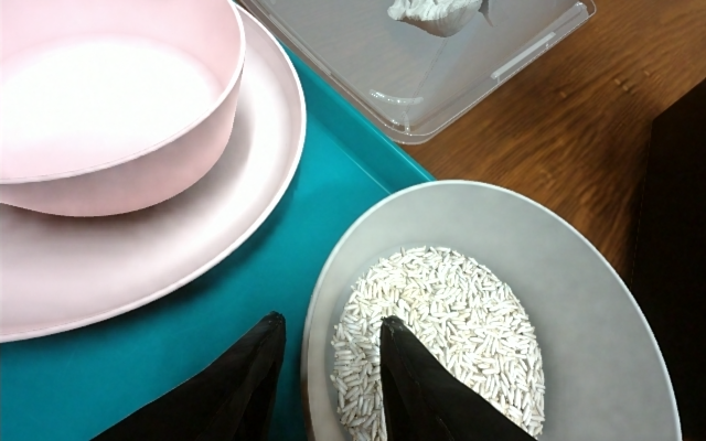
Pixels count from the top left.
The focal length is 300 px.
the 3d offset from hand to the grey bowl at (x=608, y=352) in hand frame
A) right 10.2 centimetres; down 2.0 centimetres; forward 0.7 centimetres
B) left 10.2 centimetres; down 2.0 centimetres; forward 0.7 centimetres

A

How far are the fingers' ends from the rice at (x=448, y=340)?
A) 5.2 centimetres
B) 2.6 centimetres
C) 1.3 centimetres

A

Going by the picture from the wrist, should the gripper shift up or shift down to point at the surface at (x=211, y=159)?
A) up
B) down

A

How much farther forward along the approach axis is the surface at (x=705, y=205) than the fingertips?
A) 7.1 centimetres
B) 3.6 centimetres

A

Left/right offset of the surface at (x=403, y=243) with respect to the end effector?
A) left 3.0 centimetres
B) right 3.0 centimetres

B

